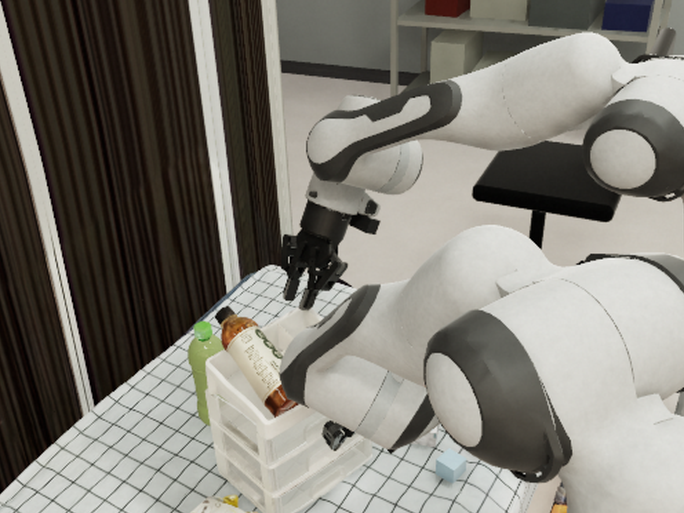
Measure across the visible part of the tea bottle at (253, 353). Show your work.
Physical span ≈ 17.5 cm
Edge pixels: (228, 317), (292, 408)
Span in pixels = √((292 − 228)² + (408 − 317)²) = 111 px
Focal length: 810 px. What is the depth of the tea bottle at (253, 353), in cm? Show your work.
Distance = focal length × physical span / span in pixels = 810 × 17.5 / 111 = 127.7 cm
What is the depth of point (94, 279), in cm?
181.0
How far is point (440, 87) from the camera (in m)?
1.000
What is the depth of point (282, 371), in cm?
94.1
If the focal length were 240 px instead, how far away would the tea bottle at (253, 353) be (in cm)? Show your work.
Distance = focal length × physical span / span in pixels = 240 × 17.5 / 111 = 37.8 cm
